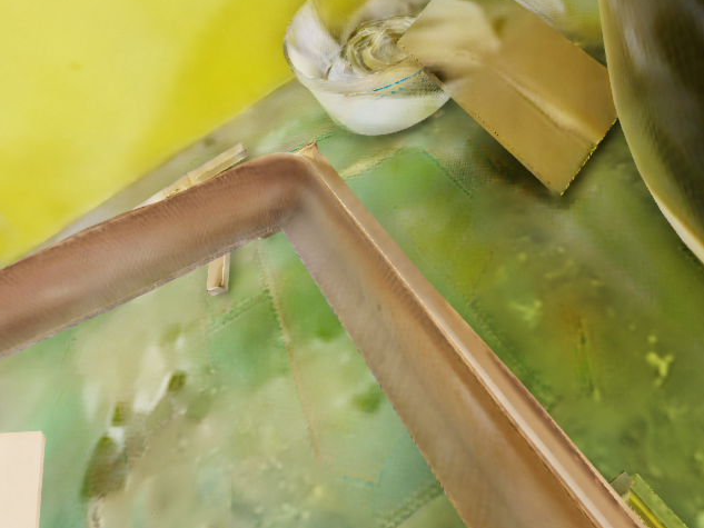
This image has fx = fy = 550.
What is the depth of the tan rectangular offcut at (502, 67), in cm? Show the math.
Real size ≈ 8.5 cm
Edges: (427, 6), (597, 145)
Size in pixels = √((597 − 427)² + (145 − 6)²) = 220 px
Distance from the camera = focal length × real size ÷ size in pixels = 550 × 8.5 ÷ 220 = 21.2 cm
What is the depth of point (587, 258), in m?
0.180
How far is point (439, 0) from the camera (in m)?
0.220
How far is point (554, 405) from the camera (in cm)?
15.6
